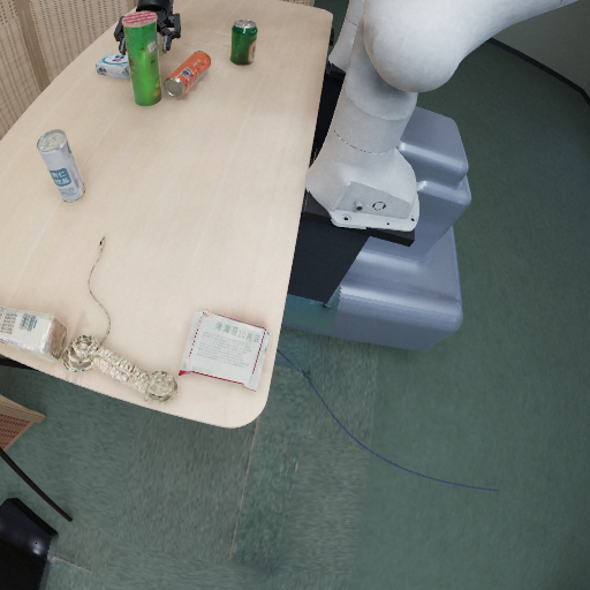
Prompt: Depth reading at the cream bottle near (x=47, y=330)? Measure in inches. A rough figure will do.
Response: 16 in

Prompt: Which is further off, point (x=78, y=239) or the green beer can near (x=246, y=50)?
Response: the green beer can near (x=246, y=50)

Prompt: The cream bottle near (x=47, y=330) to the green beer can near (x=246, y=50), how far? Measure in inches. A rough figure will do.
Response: 30 in

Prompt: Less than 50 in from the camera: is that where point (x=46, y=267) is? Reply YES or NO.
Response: YES

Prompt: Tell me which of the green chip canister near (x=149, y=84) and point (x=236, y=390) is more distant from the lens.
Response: the green chip canister near (x=149, y=84)

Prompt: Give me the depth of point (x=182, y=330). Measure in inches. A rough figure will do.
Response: 20 in

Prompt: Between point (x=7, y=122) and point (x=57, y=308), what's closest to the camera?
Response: point (x=57, y=308)

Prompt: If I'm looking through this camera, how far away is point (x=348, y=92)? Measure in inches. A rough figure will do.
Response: 17 in

